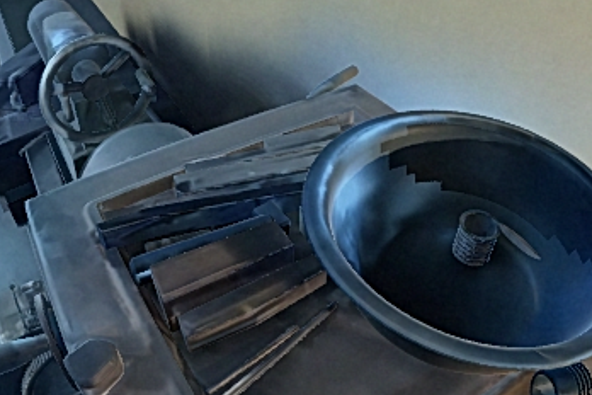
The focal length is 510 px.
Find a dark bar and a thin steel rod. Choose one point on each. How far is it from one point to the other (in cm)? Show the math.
Dark bar: pixel (249, 263), depth ≈ 29.1 cm
Thin steel rod: pixel (284, 349), depth ≈ 27.5 cm
Offset across the image ≈ 5.1 cm
Depth offset = 29.1 - 27.5 = 1.6 cm
Total distance = √(offset across the image² + depth offset²) = √(5.1² + 1.6²) = 5.3 cm
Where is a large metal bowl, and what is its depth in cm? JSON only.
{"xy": [468, 315], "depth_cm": 28.9}
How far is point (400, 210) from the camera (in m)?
0.34
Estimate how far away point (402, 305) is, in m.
0.30
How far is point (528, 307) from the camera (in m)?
0.29
